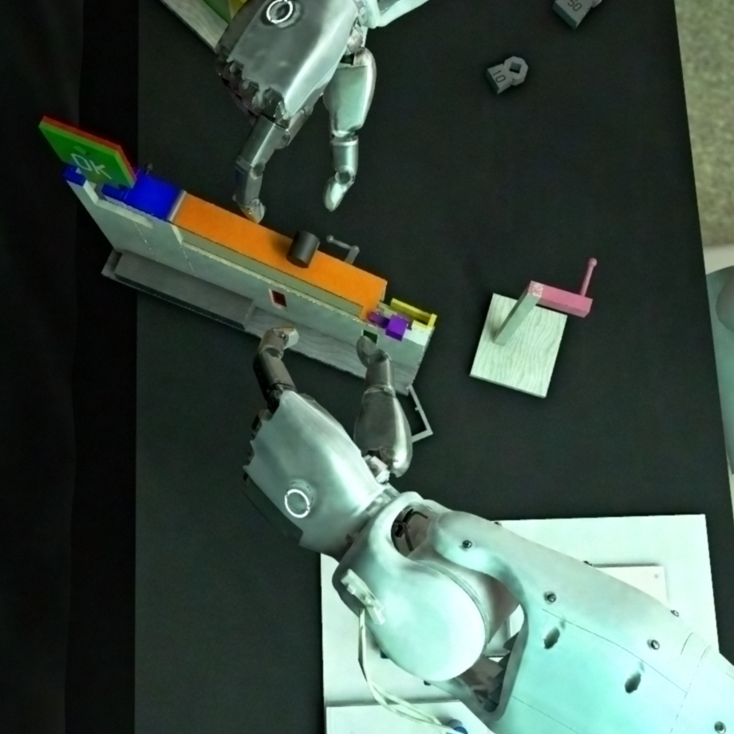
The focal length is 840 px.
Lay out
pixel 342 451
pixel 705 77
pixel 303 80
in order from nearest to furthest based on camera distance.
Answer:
pixel 342 451
pixel 303 80
pixel 705 77

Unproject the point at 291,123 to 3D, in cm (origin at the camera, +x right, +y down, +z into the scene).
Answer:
(-5.9, -18.9, 66.6)

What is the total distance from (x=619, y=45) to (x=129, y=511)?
112.2 cm

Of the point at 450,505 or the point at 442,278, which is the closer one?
the point at 450,505

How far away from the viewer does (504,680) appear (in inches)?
19.30

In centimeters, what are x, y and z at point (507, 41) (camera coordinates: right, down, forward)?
(15.6, -36.1, 95.5)

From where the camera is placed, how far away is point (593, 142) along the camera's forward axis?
930 mm

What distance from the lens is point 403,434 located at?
58.2 centimetres

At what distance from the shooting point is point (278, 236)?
72.6 centimetres

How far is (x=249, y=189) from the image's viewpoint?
639mm

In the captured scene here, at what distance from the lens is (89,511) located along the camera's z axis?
60.84 inches

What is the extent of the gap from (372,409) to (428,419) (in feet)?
0.861

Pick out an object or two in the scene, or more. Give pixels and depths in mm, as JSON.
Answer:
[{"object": "big weight", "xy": [574, 3], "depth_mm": 955}, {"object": "tag", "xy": [81, 147], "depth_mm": 663}, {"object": "wooden stand", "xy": [503, 356], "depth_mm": 862}]

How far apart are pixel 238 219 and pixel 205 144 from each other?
0.755ft

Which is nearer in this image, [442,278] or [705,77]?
[442,278]

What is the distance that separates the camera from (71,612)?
1.502 meters

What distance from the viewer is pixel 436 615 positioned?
0.491 meters

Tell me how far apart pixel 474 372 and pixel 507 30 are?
0.395 metres
